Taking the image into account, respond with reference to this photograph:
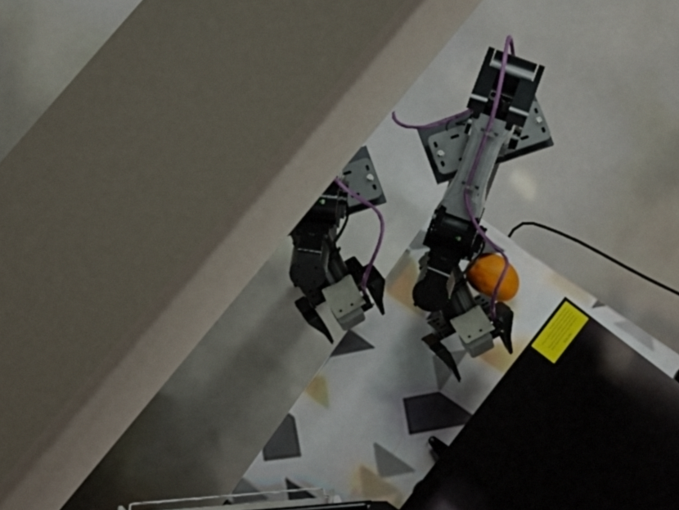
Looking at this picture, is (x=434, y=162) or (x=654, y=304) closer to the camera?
(x=434, y=162)

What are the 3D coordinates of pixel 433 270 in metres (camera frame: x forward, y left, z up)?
(3.163, -0.142, -0.023)

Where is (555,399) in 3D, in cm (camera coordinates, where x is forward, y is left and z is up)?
(295.9, -30.4, -20.4)

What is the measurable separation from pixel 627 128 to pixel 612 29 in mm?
215

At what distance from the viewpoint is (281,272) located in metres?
4.281

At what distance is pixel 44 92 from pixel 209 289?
9.883ft

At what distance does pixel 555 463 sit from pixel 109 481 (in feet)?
4.817

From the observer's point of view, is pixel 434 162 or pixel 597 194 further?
pixel 597 194

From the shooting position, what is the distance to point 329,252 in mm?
3271

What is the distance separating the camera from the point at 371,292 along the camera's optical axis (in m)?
3.366

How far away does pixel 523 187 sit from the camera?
14.198 feet

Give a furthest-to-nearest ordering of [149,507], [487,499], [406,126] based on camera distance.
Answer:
[149,507]
[406,126]
[487,499]

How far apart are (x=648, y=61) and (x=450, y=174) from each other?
39.65 inches

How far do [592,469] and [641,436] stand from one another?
3.31 inches

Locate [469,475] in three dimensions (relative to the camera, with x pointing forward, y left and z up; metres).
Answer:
(2.935, -0.182, -0.307)

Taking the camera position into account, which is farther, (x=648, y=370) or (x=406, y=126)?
(x=406, y=126)

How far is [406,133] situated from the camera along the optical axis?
434.7cm

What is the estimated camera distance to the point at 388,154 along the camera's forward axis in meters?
4.337

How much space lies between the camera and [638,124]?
14.304 feet

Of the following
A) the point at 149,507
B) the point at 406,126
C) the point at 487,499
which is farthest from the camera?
the point at 149,507

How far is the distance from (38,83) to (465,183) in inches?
57.80

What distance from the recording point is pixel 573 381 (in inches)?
116.72

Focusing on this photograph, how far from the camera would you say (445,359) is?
327.1 cm
